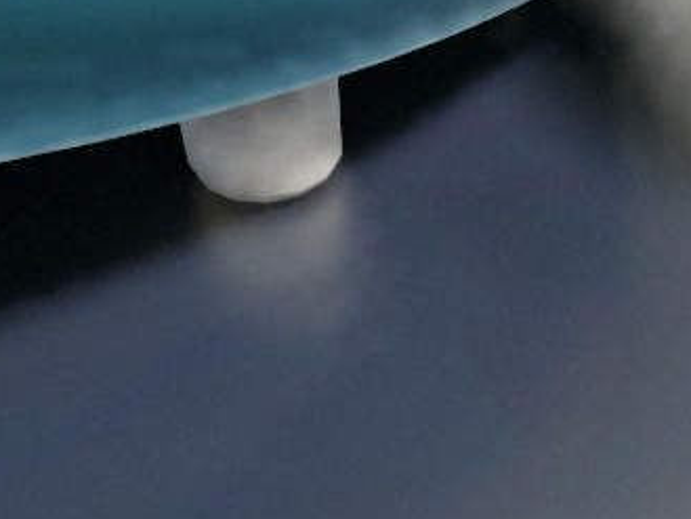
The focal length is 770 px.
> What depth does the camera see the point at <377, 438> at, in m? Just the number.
0.062
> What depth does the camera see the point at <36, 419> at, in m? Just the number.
0.066
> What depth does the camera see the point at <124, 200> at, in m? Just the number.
0.083
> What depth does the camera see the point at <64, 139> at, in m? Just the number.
0.057
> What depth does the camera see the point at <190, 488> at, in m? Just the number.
0.061
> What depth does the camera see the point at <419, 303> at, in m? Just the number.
0.071
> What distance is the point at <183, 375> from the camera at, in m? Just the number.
0.068
